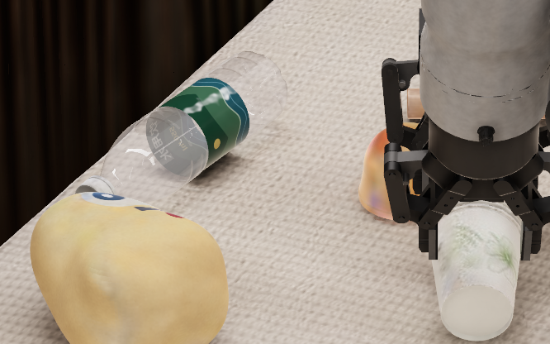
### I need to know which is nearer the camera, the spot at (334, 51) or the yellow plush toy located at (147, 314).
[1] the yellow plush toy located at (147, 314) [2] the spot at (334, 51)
[1]

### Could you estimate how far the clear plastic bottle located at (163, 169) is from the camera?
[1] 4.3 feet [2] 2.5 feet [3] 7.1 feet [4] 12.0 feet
[3]

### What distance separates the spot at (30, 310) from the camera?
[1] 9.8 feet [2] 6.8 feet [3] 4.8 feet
[2]

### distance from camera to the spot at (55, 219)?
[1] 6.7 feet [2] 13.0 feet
[1]

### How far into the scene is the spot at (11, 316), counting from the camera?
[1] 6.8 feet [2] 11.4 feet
[1]

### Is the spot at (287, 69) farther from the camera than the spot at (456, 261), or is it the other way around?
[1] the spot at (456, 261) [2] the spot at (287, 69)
[2]

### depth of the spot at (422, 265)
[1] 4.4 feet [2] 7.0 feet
[2]

